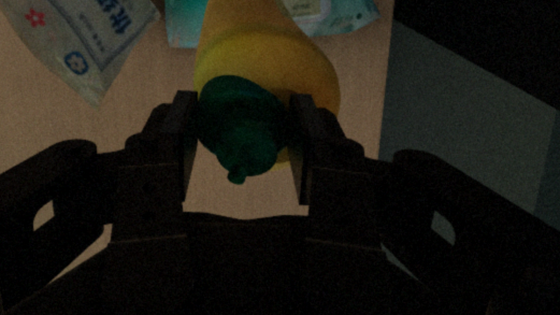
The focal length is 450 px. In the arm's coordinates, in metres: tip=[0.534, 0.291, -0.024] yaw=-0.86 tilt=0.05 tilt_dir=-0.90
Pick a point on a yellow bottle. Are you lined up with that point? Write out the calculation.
Yellow bottle: pixel (266, 37)
Going straight down, the gripper lands at: (242, 115)
Error right in the image ≈ 0.009 m
Error up in the image ≈ 0.025 m
Image right, in the arm's axes = (cos(yaw), sin(yaw)) = (cos(-0.86), sin(-0.86)) = (0.652, -0.758)
Image up, in the arm's axes = (-sin(yaw), cos(yaw)) = (0.758, 0.652)
Move = error right × image right + error up × image up = 0.009 × (0.652, -0.758) + 0.025 × (0.758, 0.652) = (0.025, 0.009) m
Goal = tip + move = (0.534, 0.291) + (0.025, 0.009) = (0.559, 0.300) m
Distance to move = √(0.025² + 0.009²) = 0.027 m
Lined up (within 0.02 m)? 0.027 ≥ 0.02, so no
